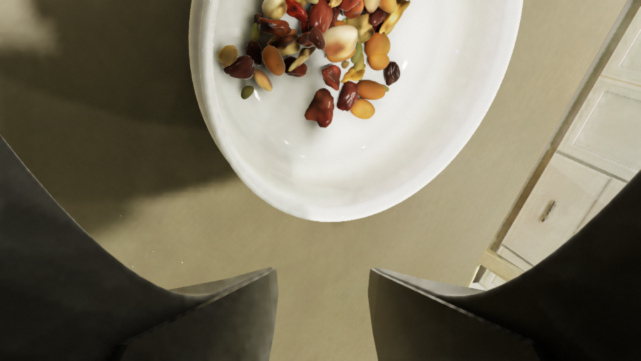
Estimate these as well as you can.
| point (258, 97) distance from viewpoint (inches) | 8 |
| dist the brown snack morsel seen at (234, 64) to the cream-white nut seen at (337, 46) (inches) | 2 |
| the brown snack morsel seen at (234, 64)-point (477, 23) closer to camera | brown snack morsel seen at (234, 64) |
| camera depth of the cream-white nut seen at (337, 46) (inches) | 8 |
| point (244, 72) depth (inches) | 7 |
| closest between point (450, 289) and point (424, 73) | point (450, 289) |
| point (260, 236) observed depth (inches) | 11 |
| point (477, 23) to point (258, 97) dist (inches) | 5 |
